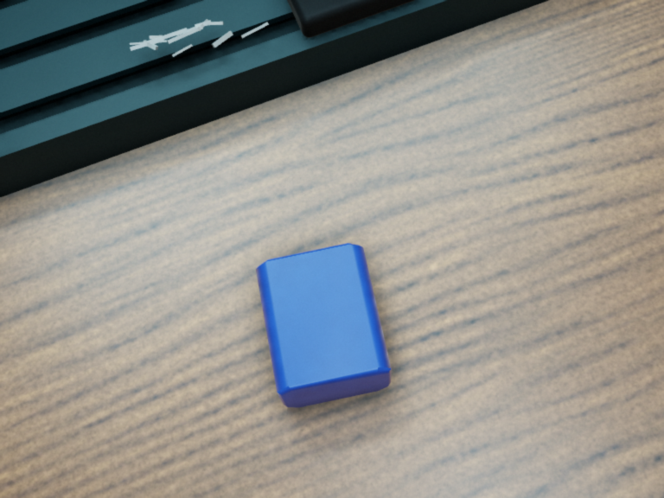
The point at column 23, row 115 is at a depth of 22.2 centimetres.
The camera is separated from the point at column 315, row 70 by 22.8 centimetres.
The direct distance between the point at column 11, row 437 and the point at column 25, row 38 works out to 10.6 centimetres.
The camera's distance to the point at column 11, row 437 comes out to 19.9 centimetres.
For the point at column 474, row 471 versus the point at column 25, row 38, the deeper object is the point at column 25, row 38.
